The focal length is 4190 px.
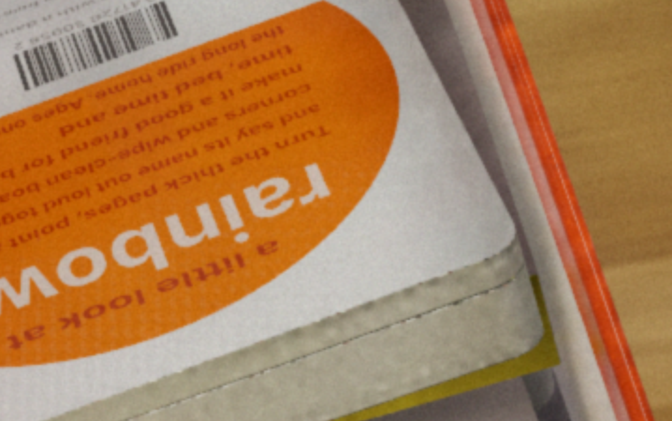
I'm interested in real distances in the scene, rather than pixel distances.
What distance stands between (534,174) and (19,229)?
7.6 cm

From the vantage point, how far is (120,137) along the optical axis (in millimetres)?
532

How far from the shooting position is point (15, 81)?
549mm

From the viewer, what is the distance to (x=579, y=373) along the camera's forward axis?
1.654ft

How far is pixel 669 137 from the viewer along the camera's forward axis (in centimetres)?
59.3

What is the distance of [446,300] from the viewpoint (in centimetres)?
49.3

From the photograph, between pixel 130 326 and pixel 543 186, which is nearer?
pixel 543 186

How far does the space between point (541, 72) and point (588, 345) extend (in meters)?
0.145

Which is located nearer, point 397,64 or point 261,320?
point 261,320

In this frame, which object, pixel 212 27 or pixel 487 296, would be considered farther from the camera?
pixel 212 27

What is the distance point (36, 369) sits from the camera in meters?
0.497

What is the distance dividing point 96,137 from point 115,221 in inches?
0.76

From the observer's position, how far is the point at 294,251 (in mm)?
502

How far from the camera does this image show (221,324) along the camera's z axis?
49.5cm

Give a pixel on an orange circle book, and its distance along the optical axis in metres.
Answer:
[102,180], 0.525 metres

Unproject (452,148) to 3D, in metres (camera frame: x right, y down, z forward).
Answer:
(0.014, -0.008, 0.511)

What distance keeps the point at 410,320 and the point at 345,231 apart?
0.053 ft

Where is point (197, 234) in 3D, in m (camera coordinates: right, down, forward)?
(-0.017, 0.003, 0.510)
